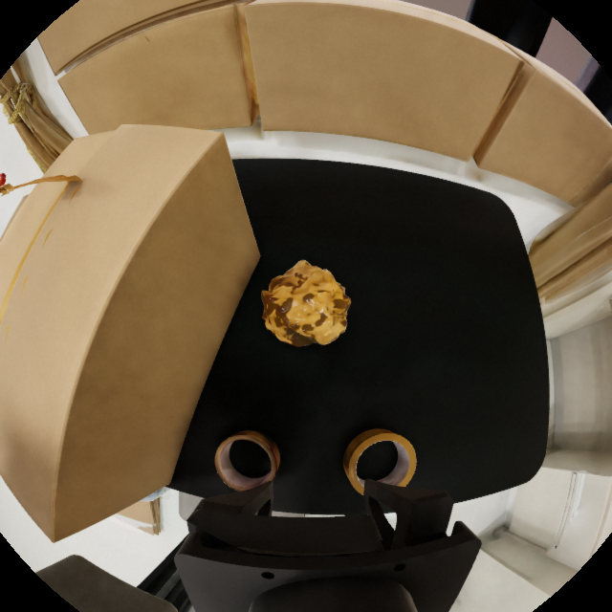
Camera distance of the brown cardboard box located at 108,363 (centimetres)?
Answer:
15.8 cm
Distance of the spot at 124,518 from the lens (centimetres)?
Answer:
73.5 cm
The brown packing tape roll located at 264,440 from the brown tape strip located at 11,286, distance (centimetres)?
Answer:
35.3 cm
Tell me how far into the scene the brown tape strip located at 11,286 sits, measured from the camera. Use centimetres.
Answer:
14.2 cm
